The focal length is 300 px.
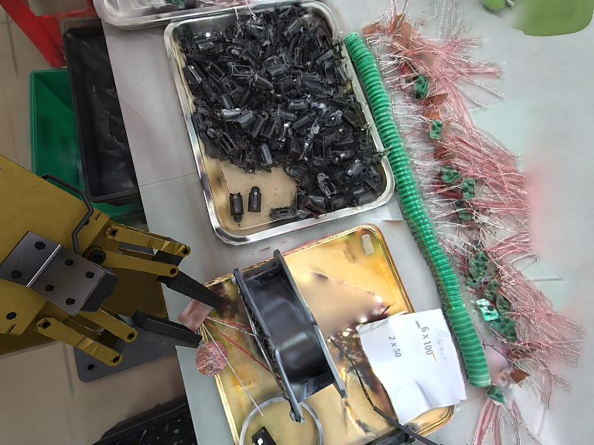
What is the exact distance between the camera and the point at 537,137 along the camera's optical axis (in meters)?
0.500

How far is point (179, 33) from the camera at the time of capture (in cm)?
44.8

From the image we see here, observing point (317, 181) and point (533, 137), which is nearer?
point (317, 181)

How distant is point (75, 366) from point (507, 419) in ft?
3.963

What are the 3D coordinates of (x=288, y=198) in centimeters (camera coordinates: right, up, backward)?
(-1.3, 3.4, -42.5)

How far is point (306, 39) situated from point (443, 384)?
0.473 metres

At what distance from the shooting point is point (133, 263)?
219mm

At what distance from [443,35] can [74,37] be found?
1.089 metres

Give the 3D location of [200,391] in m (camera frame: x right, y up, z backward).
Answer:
(-0.117, -0.205, -0.366)

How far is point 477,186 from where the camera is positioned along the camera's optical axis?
0.469 metres

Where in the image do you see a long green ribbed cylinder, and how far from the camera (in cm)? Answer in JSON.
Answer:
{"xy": [370, 72], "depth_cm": 46.1}

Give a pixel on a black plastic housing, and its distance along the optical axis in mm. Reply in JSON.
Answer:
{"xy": [267, 137], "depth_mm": 390}

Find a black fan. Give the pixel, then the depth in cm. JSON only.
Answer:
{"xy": [294, 351], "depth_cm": 22.1}

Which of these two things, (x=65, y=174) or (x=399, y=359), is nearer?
(x=399, y=359)

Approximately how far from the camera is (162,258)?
252 millimetres

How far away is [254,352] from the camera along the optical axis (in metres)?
0.327

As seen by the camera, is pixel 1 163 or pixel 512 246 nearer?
pixel 1 163

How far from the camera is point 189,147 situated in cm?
42.8

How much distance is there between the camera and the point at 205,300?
287 mm

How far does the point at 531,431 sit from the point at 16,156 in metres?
1.627
